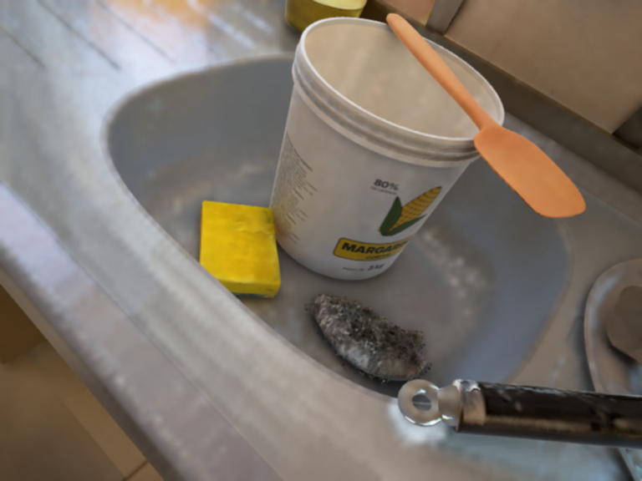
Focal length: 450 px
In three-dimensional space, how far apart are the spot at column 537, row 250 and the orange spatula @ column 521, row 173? About 16.1 centimetres.
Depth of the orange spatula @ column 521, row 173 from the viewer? About 32.4 centimetres.
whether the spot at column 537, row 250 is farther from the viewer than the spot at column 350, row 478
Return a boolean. True
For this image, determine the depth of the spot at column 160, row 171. About 46.2 centimetres.
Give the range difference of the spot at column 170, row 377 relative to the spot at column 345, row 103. About -10.1 centimetres.
